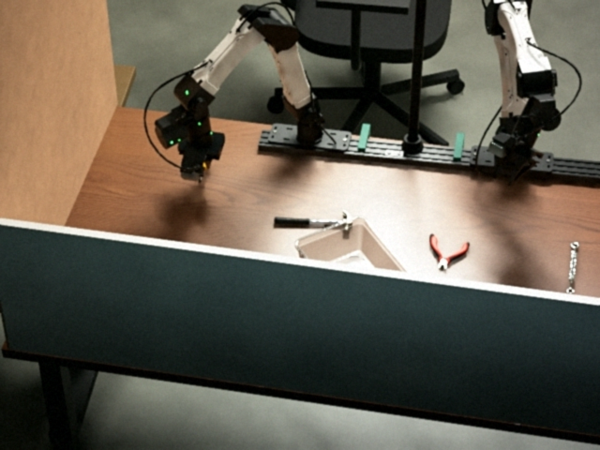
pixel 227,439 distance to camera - 4.44 metres.
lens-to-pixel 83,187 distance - 4.06 metres.
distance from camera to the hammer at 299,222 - 3.95 metres.
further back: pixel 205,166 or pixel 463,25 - Pixel 463,25.
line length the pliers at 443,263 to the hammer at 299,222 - 0.36 metres.
